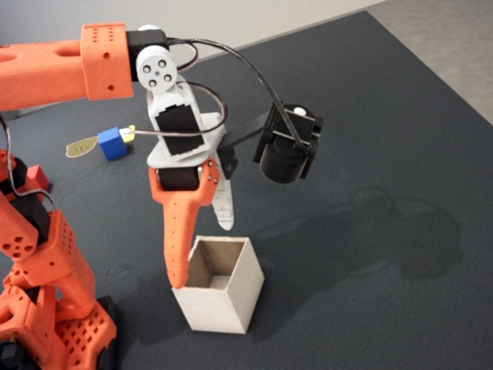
far object the box at (227, 308) vs the blue cube at (107, 143) = the blue cube
the blue cube at (107, 143) aperture needed = 3.3 cm
